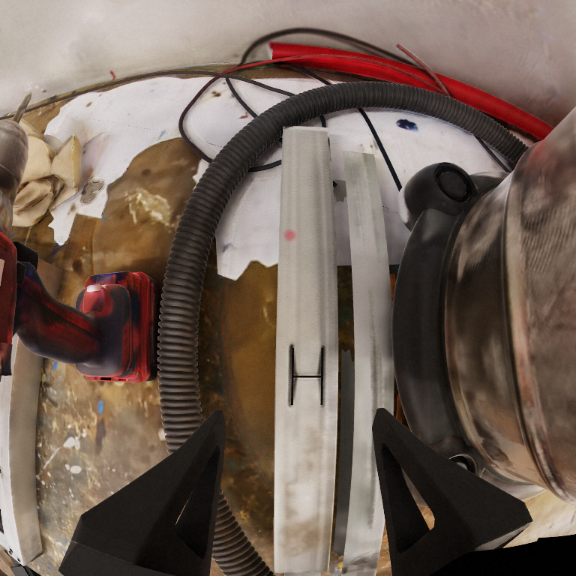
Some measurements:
Please tell me the depth of the metal stud at pixel (304,183) as seen from the camera. [cm] Answer: 26.8
Depth ordering question: the power cord at pixel (199,152) in front of the metal track at pixel (371,386) relative to the camera? (yes/no) Answer: No.
Depth check: is point (517,148) in front of point (523,424) from the camera's point of view? (yes/no) Answer: No.
How far does the metal track at pixel (371,386) sit from the metal stud at pixel (304,183)? [cm] Answer: 19.4
